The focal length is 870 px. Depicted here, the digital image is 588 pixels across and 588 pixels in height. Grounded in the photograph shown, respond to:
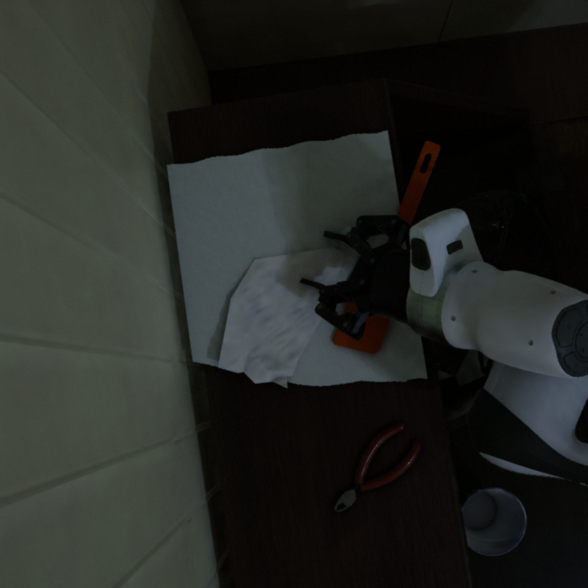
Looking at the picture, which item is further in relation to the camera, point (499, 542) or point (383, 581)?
point (499, 542)

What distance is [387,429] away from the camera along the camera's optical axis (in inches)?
39.65

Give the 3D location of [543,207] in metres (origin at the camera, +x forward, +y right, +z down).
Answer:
(1.296, 0.373, -0.128)

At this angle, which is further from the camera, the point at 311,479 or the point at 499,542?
the point at 499,542

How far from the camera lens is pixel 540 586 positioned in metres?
1.239

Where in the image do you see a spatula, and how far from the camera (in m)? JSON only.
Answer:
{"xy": [412, 194], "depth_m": 1.033}

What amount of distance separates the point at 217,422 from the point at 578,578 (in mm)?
598

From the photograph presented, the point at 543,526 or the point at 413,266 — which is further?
the point at 543,526

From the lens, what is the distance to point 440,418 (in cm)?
101.4

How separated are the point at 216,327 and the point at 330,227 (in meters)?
0.180

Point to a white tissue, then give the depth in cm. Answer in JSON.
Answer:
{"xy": [262, 302], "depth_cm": 102.8}

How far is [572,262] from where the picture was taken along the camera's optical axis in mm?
1285

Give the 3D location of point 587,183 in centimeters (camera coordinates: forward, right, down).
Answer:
(129.7, 43.8, -16.5)

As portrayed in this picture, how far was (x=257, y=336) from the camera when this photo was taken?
1025mm

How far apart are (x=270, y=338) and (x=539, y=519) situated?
51.8 centimetres

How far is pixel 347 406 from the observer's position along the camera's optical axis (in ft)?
3.343

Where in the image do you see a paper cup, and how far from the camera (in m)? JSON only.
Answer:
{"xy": [491, 509], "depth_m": 1.246}

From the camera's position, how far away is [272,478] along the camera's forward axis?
1013 mm

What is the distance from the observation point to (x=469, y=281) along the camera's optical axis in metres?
0.818

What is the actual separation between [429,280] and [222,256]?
29.8cm

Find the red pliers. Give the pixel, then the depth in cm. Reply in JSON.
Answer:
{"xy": [412, 454], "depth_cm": 100.1}
